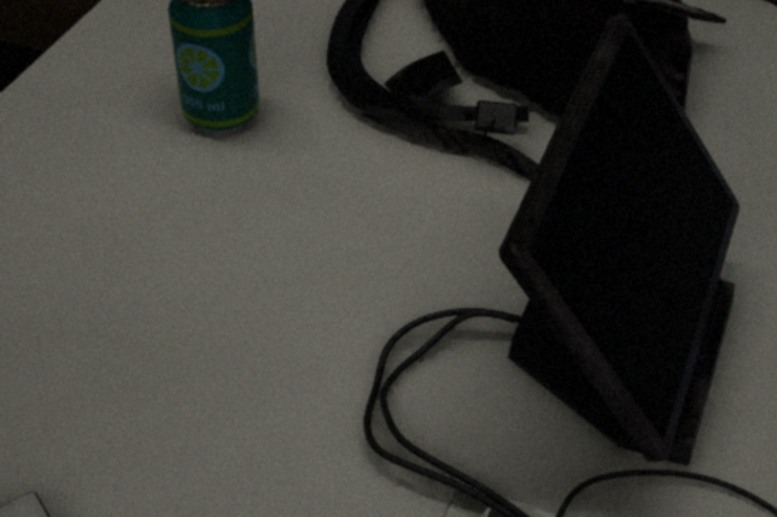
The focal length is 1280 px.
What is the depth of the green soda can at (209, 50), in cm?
101.5
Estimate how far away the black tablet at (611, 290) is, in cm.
88.7
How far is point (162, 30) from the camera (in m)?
1.18
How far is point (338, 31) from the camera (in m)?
1.15
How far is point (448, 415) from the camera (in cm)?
86.2
